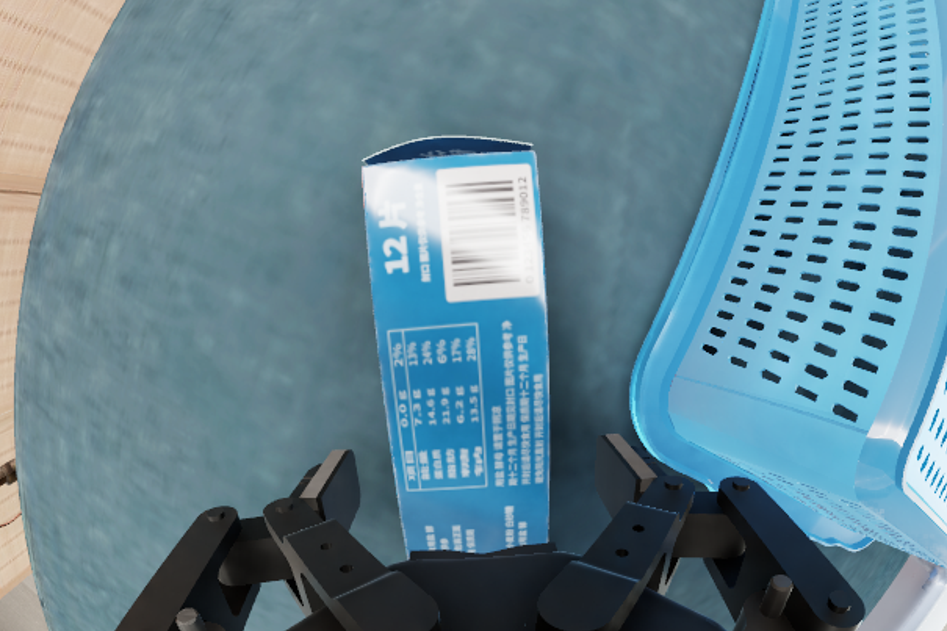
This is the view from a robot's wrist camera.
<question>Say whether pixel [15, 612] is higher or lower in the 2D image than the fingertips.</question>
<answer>lower</answer>
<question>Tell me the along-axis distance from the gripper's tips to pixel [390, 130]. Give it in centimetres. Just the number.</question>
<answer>2.6</answer>
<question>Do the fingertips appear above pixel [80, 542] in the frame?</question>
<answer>yes</answer>
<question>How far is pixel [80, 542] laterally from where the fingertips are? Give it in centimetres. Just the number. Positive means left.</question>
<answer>27.0</answer>
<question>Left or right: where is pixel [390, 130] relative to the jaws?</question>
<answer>left</answer>
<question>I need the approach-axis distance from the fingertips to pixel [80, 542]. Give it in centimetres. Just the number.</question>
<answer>2.6</answer>
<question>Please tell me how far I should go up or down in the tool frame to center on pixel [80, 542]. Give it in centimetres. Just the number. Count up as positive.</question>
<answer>-9.7</answer>
